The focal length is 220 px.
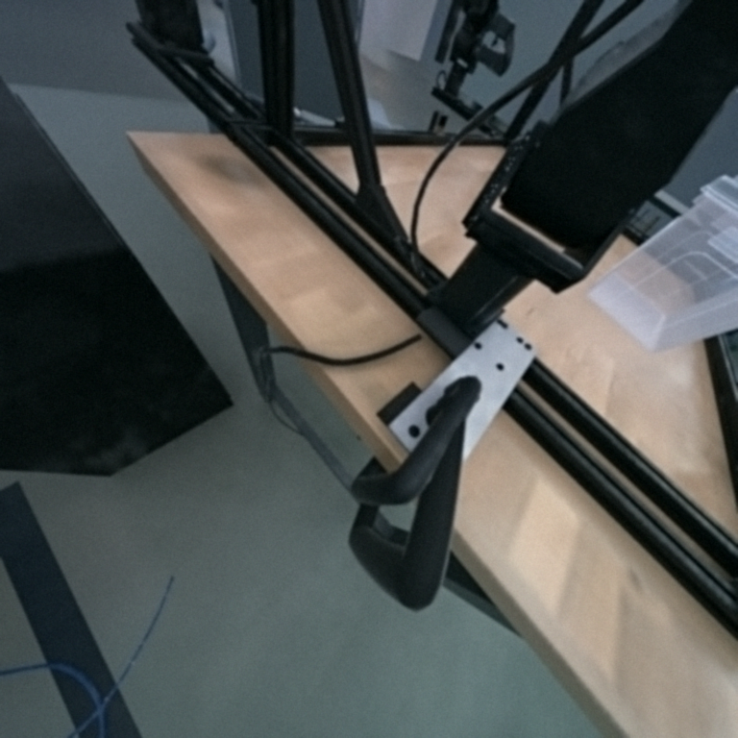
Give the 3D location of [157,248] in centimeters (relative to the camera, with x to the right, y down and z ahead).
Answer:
(-99.9, -56.8, 104.2)

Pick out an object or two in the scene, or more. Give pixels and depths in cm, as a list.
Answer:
- clear plastic box (685,286): 30.4 cm

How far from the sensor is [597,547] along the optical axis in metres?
0.18

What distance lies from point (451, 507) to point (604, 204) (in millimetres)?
196

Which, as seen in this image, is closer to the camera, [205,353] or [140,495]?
[140,495]

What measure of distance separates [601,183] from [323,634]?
1.03 meters

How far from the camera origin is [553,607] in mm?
148

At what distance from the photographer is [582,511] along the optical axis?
0.19m

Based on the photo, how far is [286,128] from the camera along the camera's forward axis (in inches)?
11.64

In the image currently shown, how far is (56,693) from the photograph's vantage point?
1.553 feet

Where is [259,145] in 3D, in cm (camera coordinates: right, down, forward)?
(-13.5, -27.8, 27.5)

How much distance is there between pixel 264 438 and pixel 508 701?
111.9cm

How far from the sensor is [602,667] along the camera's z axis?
0.14 m

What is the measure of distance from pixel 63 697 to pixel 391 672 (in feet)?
2.47

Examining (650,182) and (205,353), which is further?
(205,353)

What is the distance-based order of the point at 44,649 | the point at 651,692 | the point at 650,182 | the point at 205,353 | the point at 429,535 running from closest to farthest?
the point at 429,535 < the point at 650,182 < the point at 651,692 < the point at 44,649 < the point at 205,353

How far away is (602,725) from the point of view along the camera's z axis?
0.473 feet

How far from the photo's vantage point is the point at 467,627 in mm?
728
